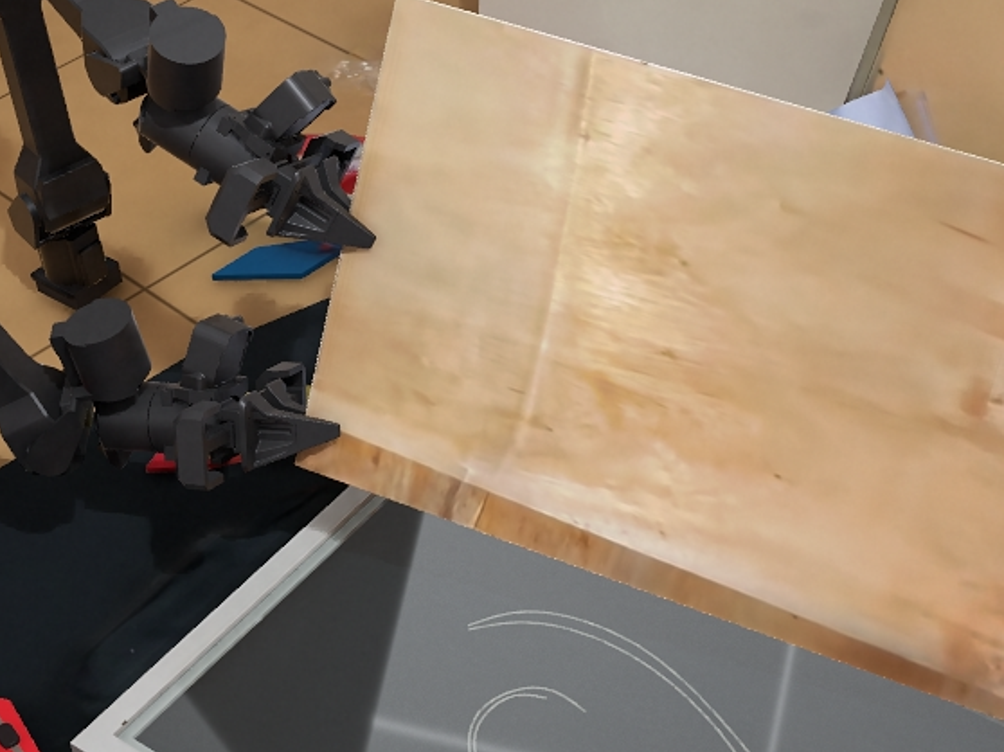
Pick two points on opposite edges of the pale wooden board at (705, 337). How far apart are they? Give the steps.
Real size ≈ 38.3 cm
Endpoints: (634, 588), (773, 99)
Size in pixels = √((773 - 634)² + (588 - 99)²) = 508 px
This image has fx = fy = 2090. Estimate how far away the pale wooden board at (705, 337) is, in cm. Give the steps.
Depth = focal length · real size / size in pixels = 2090 · 38.3 / 508 = 157.6 cm
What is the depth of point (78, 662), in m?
1.66
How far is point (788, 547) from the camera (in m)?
1.52
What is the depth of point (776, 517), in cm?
151.9
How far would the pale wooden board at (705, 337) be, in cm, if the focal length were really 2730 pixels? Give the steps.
Depth = focal length · real size / size in pixels = 2730 · 38.3 / 508 = 205.8 cm
